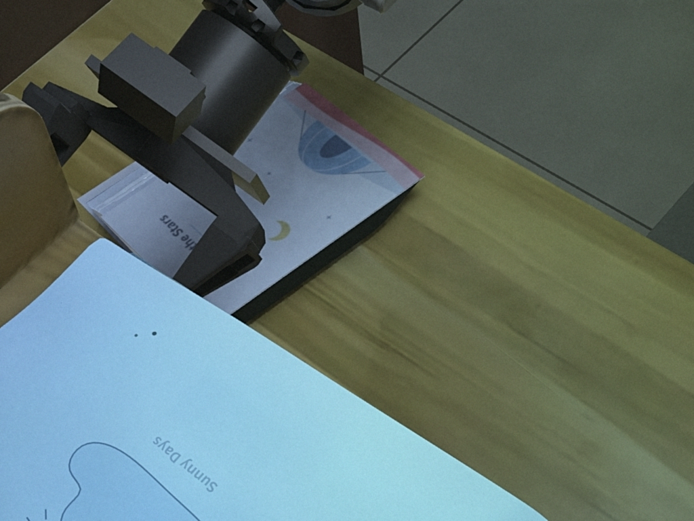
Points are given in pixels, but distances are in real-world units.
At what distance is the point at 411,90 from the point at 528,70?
0.171 metres

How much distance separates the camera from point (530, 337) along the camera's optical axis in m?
0.944

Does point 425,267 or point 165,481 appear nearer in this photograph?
point 165,481

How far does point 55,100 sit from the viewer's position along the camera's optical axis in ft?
2.318

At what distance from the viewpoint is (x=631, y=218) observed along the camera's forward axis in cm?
191.2

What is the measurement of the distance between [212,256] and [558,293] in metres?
0.333

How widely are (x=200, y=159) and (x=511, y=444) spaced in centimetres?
30.7

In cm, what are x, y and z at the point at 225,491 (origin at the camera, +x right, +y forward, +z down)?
(-4.3, 51.0, 8.1)

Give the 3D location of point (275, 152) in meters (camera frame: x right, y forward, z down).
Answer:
(-0.050, 1.023, -0.076)

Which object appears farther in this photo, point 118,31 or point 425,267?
point 118,31

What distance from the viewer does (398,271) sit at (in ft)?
3.224

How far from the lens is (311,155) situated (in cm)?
101.6

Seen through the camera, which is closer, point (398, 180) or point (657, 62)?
point (398, 180)

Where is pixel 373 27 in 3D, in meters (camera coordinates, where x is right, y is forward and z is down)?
(0.039, 2.153, -0.346)

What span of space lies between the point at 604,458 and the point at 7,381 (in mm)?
451

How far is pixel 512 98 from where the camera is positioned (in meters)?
2.050

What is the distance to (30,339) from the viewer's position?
561mm

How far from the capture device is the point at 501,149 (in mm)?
1997

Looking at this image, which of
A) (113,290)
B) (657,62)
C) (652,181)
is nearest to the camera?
(113,290)

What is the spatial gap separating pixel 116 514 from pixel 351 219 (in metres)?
0.488

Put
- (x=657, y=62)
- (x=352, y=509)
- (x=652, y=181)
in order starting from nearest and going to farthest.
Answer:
(x=352, y=509)
(x=652, y=181)
(x=657, y=62)

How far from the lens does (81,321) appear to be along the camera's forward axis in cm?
56.3

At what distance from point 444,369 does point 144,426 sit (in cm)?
42.9
